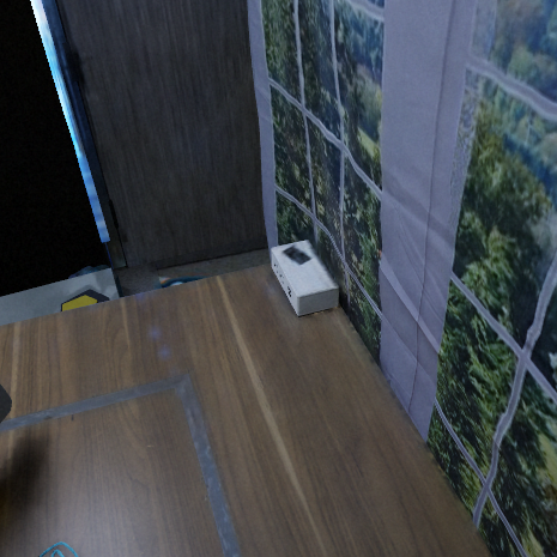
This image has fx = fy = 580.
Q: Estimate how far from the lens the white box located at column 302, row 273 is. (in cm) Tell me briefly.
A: Somewhere near 95.3 centimeters.
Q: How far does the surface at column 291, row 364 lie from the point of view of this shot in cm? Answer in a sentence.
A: The depth is 86.4 centimeters.
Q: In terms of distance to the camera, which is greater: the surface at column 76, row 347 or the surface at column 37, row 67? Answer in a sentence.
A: I think the surface at column 37, row 67.
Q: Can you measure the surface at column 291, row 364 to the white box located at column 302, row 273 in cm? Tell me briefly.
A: Best guess: 16.5 centimeters.
